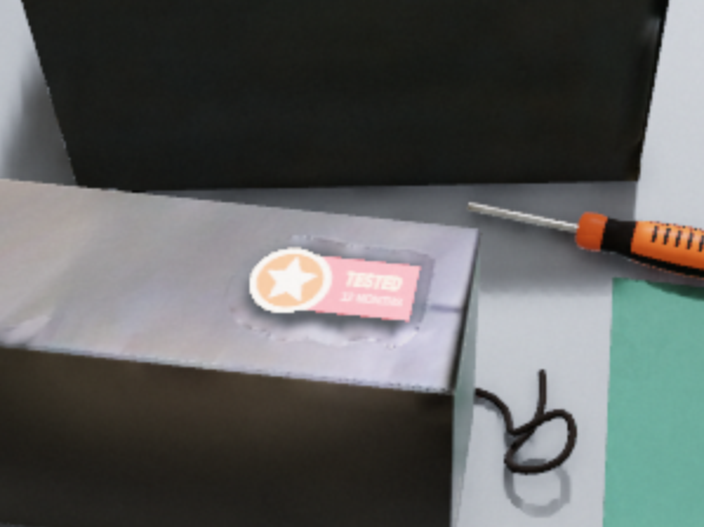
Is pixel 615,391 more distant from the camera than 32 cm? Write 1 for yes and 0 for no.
1
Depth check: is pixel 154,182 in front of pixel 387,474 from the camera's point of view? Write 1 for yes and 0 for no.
0
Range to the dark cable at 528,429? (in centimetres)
64.2
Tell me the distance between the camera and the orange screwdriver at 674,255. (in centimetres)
71.6
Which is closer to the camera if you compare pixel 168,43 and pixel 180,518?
pixel 180,518
